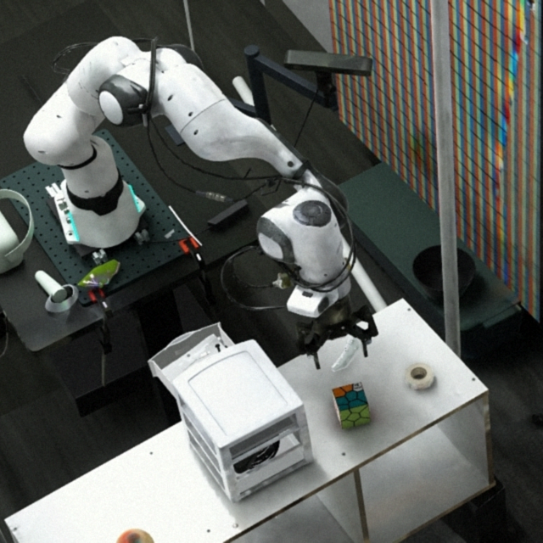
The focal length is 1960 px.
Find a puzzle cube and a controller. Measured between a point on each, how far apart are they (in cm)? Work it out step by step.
Puzzle cube: pixel (355, 396), depth ~ 372.5 cm
Controller: pixel (53, 291), depth ~ 414.5 cm
Difference in the image plane ~ 63.8 cm
Depth difference = 414.5 - 372.5 = 42.0 cm
Total distance = sqrt(difference in the image plane**2 + depth difference**2) = sqrt(63.8**2 + 42.0**2) = 76.4 cm
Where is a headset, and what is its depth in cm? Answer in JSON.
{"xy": [2, 241], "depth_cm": 418.4}
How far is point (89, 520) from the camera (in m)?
3.699
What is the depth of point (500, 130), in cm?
442.2
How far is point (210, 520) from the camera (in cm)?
365.5
